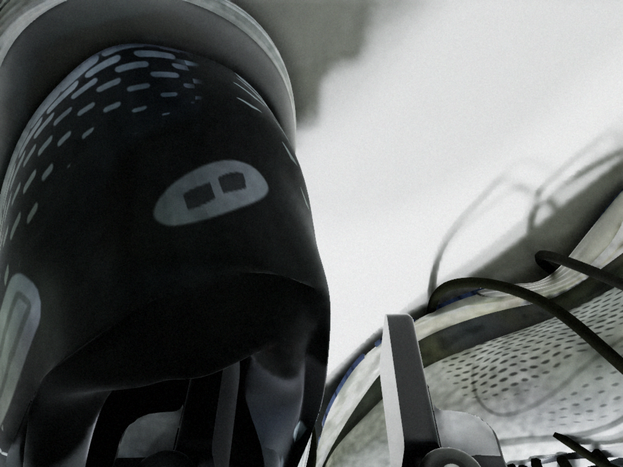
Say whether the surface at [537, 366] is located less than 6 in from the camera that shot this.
no
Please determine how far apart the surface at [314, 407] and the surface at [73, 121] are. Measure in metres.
~0.089 m
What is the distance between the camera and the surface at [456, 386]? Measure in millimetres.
~230 mm
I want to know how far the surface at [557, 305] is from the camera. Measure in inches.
~7.8 in
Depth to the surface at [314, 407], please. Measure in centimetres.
~14.8 cm
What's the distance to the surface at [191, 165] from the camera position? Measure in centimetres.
~9.9 cm
